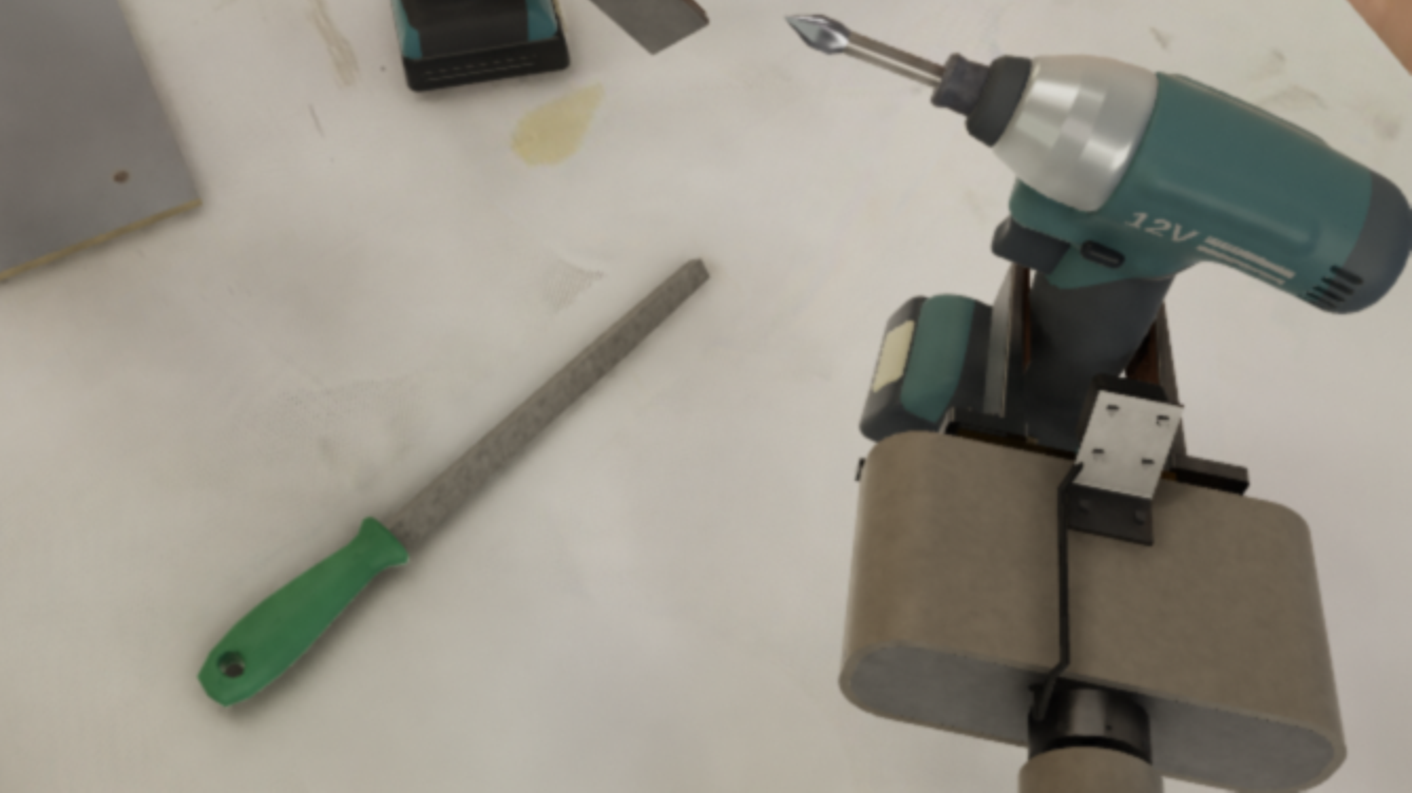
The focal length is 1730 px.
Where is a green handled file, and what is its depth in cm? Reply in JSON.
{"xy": [283, 621], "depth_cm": 73.8}
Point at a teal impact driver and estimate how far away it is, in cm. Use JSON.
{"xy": [1145, 169], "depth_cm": 53.6}
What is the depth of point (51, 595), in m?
0.768
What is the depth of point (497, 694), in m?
0.745
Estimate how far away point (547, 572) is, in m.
0.773
